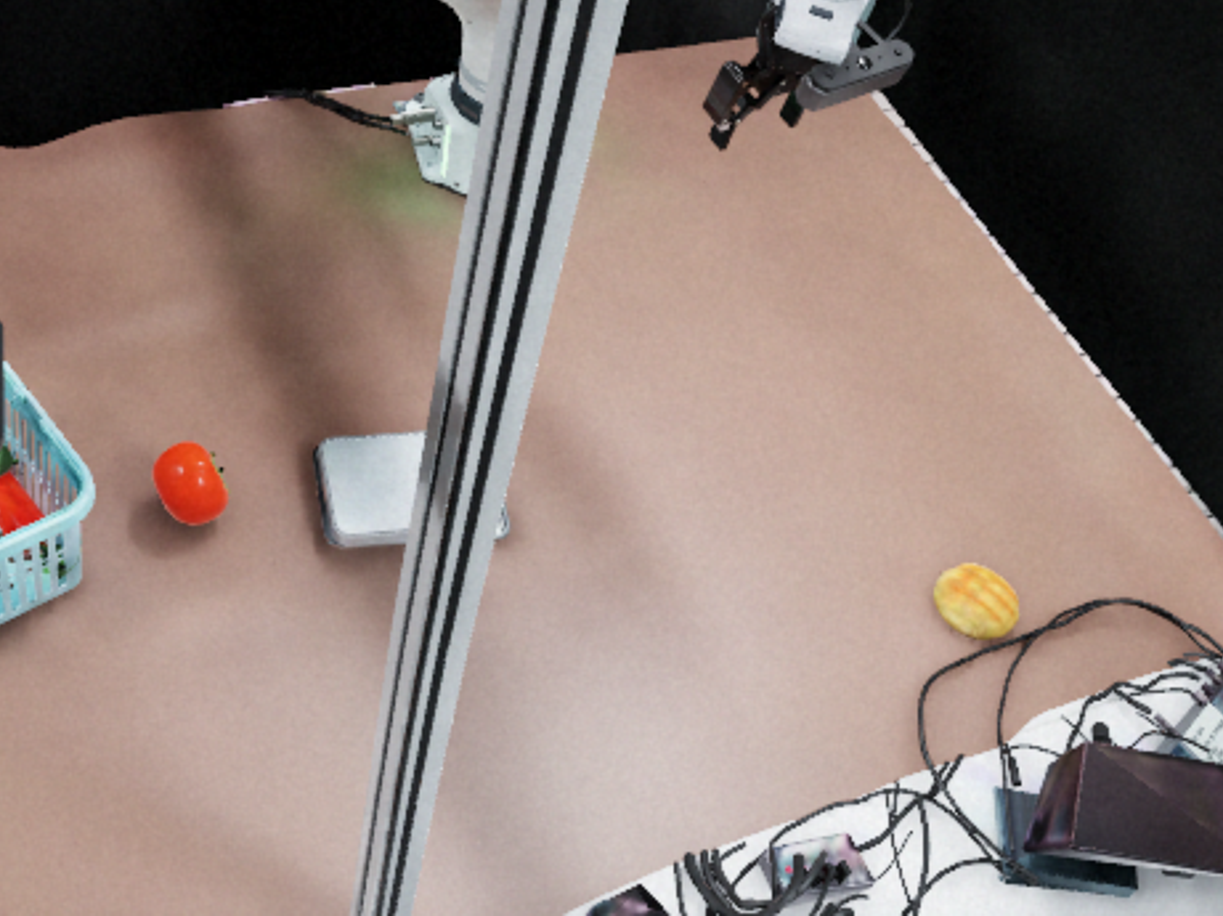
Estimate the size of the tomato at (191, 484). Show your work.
Physical size ≈ 8.6 cm
Edge pixels: (172, 446), (209, 520)
Apparent size = √((209 − 172)² + (520 − 446)²) = 83 px
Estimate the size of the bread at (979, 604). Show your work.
Physical size ≈ 9.6 cm
Edge pixels: (945, 571), (1006, 631)
Apparent size = √((1006 − 945)² + (631 − 571)²) = 86 px
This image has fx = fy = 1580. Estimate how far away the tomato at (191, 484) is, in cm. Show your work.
Depth = focal length × physical size ÷ apparent size = 1580 × 8.6 ÷ 83 = 163.7 cm
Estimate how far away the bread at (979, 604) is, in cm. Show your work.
Depth = focal length × physical size ÷ apparent size = 1580 × 9.6 ÷ 86 = 176.4 cm
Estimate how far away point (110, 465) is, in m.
1.726
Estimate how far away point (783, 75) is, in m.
1.485
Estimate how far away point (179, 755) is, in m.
1.523
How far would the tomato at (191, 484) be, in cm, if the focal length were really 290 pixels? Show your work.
Depth = focal length × physical size ÷ apparent size = 290 × 8.6 ÷ 83 = 30.0 cm
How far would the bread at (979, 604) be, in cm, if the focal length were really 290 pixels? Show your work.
Depth = focal length × physical size ÷ apparent size = 290 × 9.6 ÷ 86 = 32.4 cm
